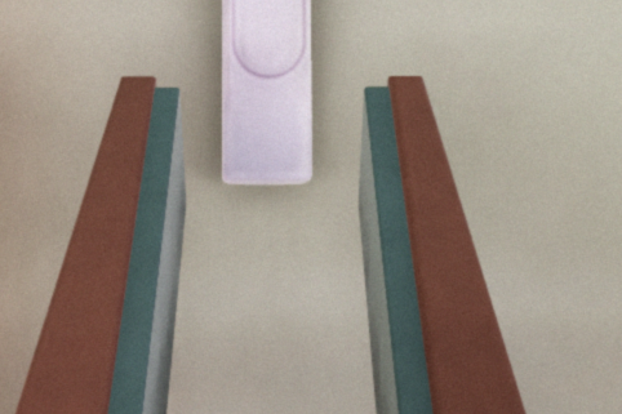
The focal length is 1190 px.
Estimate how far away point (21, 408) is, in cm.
10.5
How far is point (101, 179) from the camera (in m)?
0.130
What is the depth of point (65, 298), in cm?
11.6
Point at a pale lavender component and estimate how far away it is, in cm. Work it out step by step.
Location: (270, 151)
Edge pixels: (221, 7), (311, 7)
Size in the image = 311 - 221 = 90 px
Real size ~ 1.4 cm
Depth = focal length * real size / size in the image = 1190 * 1.4 / 90 = 18.5 cm
